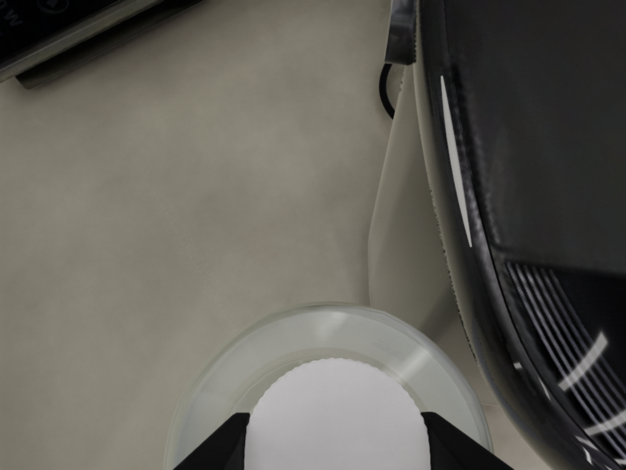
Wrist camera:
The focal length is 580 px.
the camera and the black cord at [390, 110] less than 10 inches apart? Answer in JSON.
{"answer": false}
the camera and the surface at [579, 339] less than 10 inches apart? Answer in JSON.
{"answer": true}
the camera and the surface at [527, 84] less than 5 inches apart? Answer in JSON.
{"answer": false}
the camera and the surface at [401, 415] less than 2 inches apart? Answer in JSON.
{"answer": false}
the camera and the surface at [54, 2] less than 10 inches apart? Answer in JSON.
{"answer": false}
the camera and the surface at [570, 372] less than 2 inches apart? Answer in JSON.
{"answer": false}
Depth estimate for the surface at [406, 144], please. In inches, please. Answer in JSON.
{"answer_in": 9.7}
